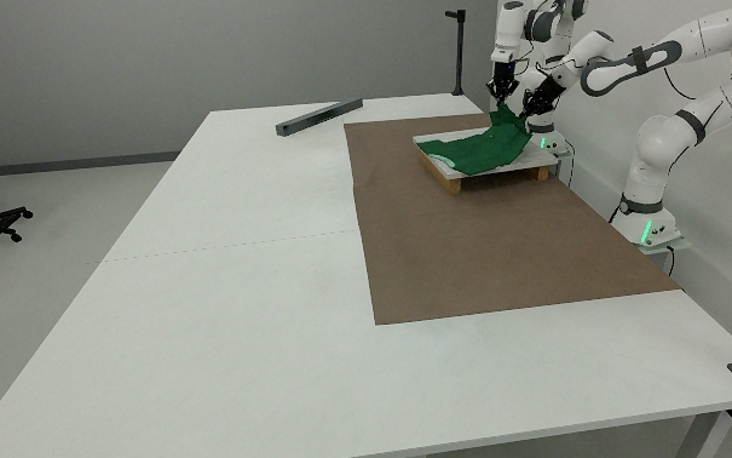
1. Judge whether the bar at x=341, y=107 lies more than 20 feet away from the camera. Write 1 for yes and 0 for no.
0
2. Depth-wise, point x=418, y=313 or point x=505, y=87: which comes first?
point x=418, y=313
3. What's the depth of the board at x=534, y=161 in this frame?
5.3 feet
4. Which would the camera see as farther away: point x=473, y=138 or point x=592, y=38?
point x=473, y=138
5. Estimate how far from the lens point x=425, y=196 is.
5.3 feet
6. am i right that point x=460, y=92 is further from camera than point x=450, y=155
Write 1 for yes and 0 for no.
1
